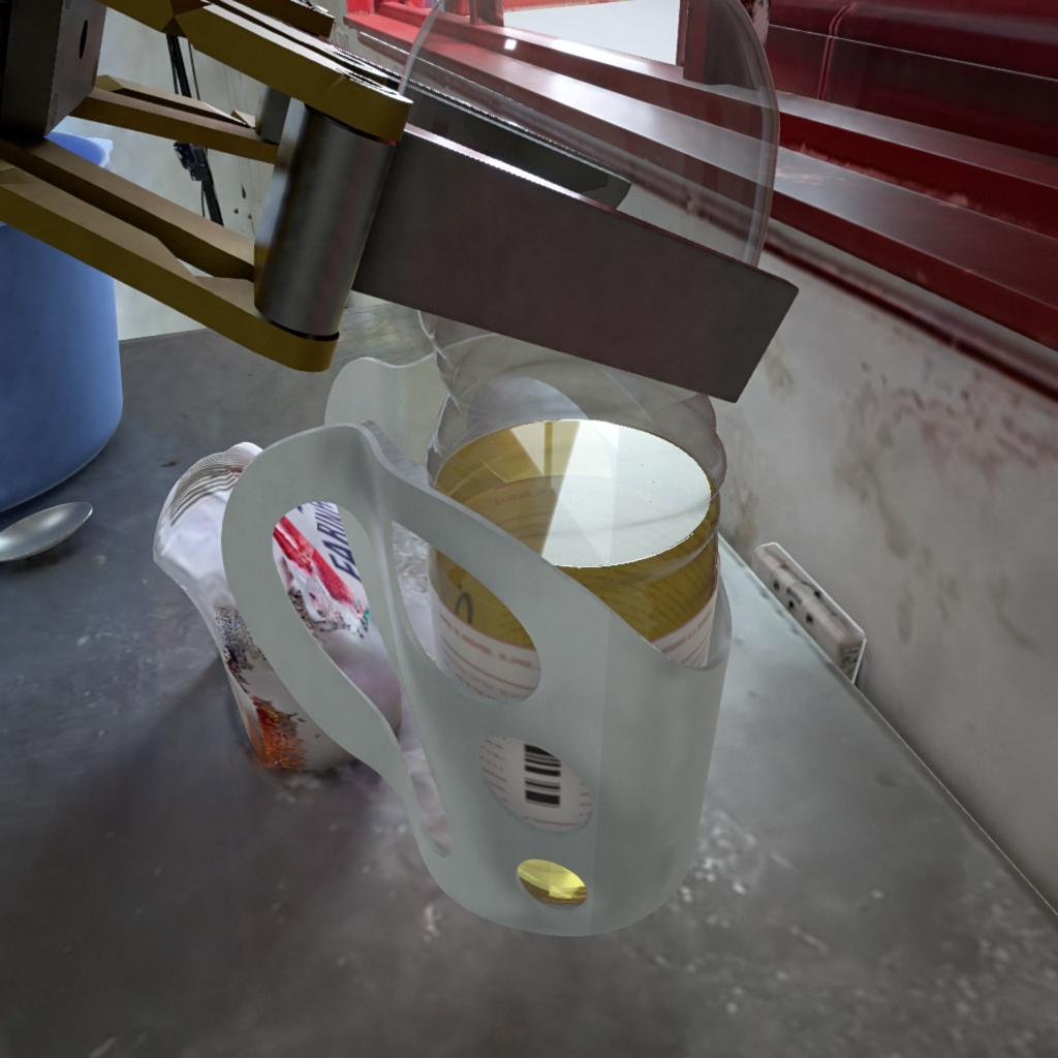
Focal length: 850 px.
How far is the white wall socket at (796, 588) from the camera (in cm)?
45.3
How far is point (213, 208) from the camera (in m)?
1.629
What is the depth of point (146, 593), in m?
0.461
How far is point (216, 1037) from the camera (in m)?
0.278
